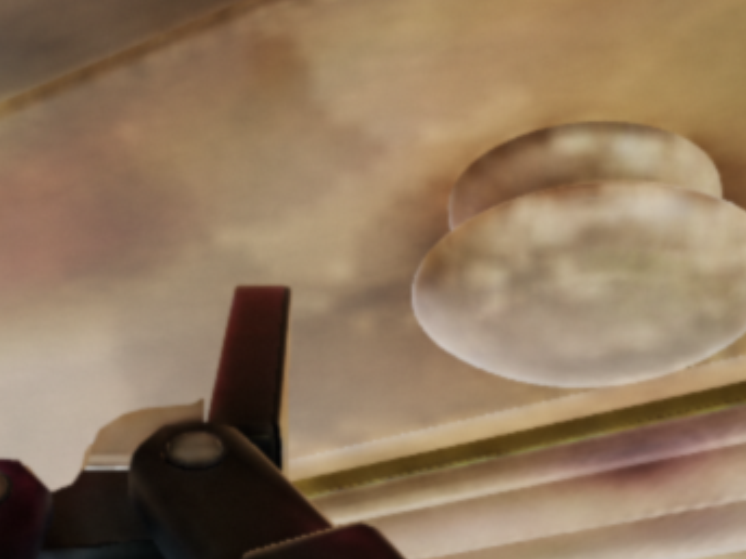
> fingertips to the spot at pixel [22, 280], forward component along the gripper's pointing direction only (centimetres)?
2.0 centimetres
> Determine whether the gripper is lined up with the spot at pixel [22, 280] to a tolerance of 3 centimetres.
No
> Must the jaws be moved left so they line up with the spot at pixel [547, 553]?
No
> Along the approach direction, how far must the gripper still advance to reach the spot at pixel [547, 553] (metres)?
0.059 metres
